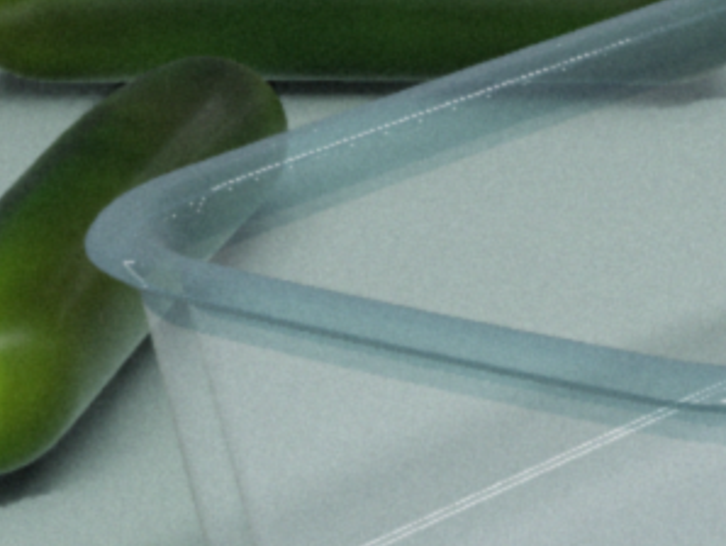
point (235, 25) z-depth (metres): 0.85
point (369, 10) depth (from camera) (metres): 0.84
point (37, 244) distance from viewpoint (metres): 0.66
